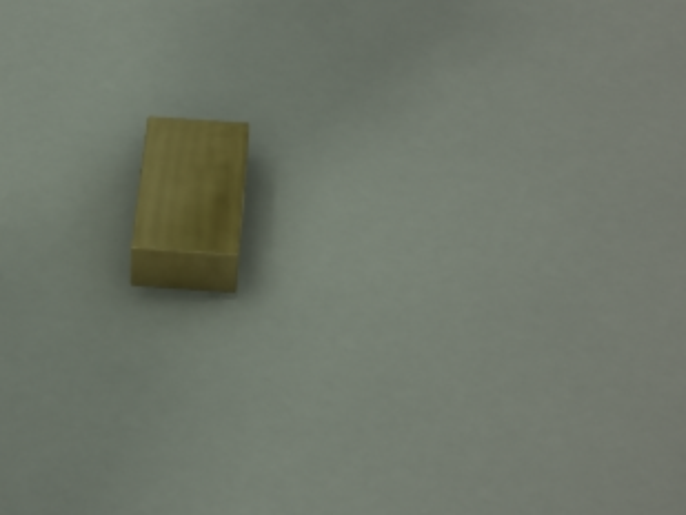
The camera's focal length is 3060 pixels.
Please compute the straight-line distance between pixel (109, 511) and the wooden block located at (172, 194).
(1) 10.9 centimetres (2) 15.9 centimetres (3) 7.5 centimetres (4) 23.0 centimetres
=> (1)
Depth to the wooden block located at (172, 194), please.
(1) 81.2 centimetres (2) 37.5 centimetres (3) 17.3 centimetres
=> (1)
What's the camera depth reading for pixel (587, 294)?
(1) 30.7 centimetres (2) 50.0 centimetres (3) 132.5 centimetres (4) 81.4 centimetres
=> (4)
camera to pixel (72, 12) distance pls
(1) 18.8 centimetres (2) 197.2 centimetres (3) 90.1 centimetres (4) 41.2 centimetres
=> (3)
